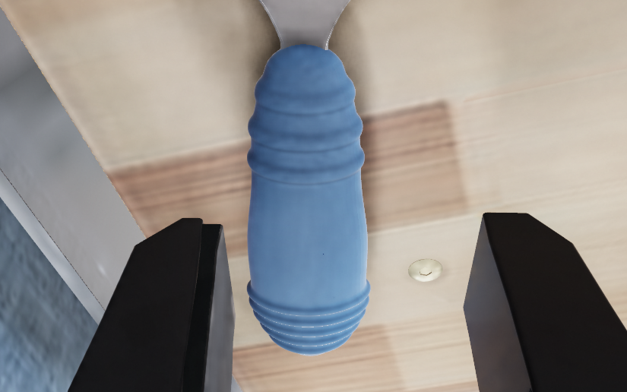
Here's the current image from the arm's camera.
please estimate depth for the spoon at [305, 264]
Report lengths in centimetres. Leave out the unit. 13.7
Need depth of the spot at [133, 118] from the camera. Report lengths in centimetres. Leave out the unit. 13.8
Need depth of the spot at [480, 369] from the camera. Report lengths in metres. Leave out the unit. 0.110
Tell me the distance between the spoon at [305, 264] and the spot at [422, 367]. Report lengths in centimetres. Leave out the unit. 6.8
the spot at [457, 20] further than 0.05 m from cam Yes.
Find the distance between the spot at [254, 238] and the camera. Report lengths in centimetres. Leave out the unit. 13.7
